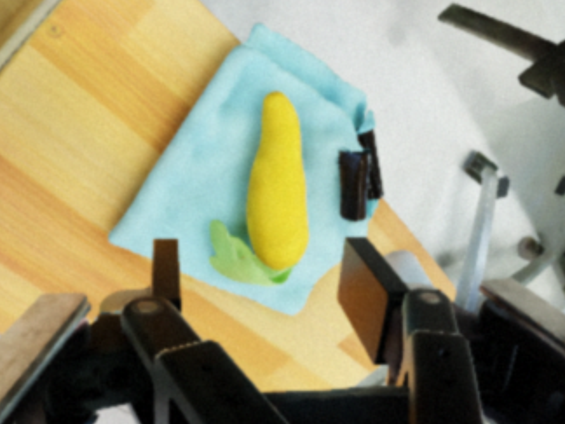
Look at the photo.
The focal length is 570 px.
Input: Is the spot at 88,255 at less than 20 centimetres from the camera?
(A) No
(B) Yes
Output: (A)
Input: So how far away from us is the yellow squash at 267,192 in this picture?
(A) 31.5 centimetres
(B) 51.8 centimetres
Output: (A)
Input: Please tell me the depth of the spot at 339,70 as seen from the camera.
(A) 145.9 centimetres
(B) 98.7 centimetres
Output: (B)
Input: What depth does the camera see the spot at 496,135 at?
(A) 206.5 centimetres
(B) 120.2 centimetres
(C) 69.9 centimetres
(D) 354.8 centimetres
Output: (B)
